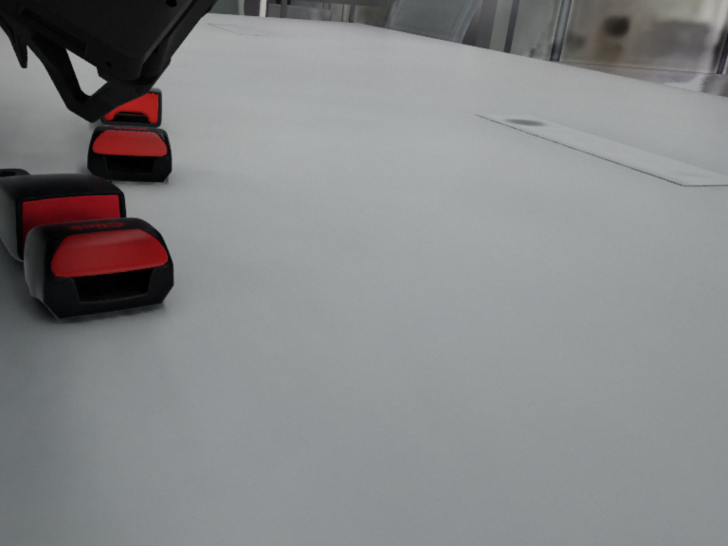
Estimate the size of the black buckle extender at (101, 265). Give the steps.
Real size ≈ 5.7 cm
Opposite edges: (24, 274), (171, 258)
Apparent size = √((171 − 24)² + (274 − 258)²) = 148 px
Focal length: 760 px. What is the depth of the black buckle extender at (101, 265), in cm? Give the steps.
Distance from the camera = focal length × real size ÷ apparent size = 760 × 5.7 ÷ 148 = 29.3 cm
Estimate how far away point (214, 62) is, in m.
1.132
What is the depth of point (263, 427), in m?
0.233
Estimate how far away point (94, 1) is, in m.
0.261
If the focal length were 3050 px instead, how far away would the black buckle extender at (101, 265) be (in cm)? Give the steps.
Distance from the camera = focal length × real size ÷ apparent size = 3050 × 5.7 ÷ 148 = 117.5 cm
